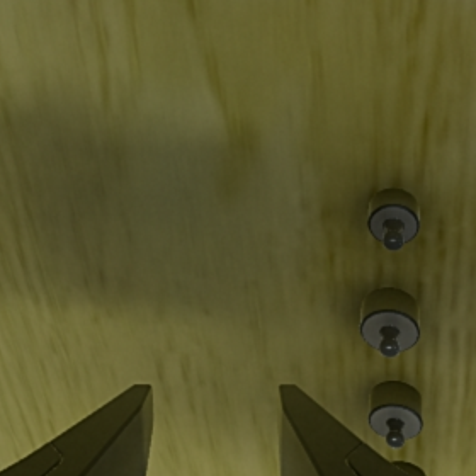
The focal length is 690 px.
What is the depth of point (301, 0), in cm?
14.0
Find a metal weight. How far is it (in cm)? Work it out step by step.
Location: (378, 328)
Edge pixels: (390, 287), (390, 357)
Apparent size = 357 - 287 = 70 px
Physical size: about 1.7 cm
Distance = focal length * physical size / apparent size = 690 * 1.7 / 70 = 16.8 cm
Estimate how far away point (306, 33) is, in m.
0.144
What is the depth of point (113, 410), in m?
0.134
